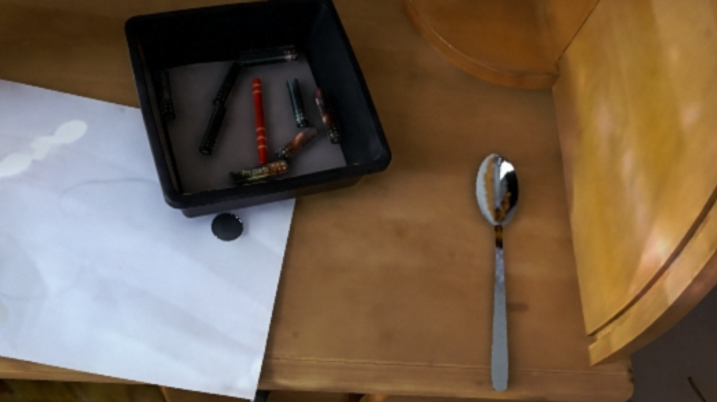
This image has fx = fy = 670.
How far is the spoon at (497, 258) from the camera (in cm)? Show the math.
Actual size ≈ 20.0 cm
Edge pixels: (497, 153), (497, 391)
Apparent size = 391 - 153 = 238 px
Depth = focal length * actual size / apparent size = 670 * 20.0 / 238 = 56.3 cm
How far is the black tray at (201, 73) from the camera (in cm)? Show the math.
Actual size ≈ 17.4 cm
Edge pixels: (143, 121), (363, 77)
Apparent size = sqrt((363 - 143)^2 + (121 - 77)^2) = 224 px
Depth = focal length * actual size / apparent size = 670 * 17.4 / 224 = 52.0 cm
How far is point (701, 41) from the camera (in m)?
0.422
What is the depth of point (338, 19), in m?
0.559
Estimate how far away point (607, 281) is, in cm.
51.4
